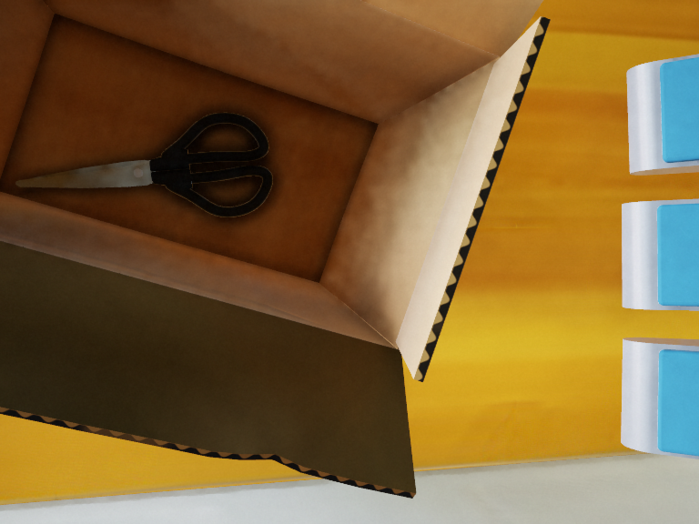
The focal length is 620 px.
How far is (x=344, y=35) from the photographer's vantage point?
0.918ft

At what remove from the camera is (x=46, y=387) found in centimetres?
18.1

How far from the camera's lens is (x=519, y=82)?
186mm

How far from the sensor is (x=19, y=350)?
18.6 centimetres

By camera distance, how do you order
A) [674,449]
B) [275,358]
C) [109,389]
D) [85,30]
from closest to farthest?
1. [674,449]
2. [109,389]
3. [275,358]
4. [85,30]

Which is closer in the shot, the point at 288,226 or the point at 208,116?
the point at 208,116

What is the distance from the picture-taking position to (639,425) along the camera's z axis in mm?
137

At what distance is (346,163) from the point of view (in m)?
0.449

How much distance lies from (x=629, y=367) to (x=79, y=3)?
0.358 metres

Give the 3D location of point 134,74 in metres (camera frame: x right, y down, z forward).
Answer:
(-0.142, -0.125, 0.418)

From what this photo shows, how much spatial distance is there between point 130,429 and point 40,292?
2.31 inches

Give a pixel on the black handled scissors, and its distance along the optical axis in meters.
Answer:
[114, 175], 0.414 meters

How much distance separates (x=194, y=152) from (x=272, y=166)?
0.054 metres

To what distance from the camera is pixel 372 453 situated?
201 millimetres

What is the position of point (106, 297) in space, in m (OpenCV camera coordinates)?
(-0.082, 0.012, 0.212)

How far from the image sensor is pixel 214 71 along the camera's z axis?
0.428 m

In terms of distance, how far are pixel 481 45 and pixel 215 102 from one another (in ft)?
0.783

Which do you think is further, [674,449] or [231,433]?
[231,433]
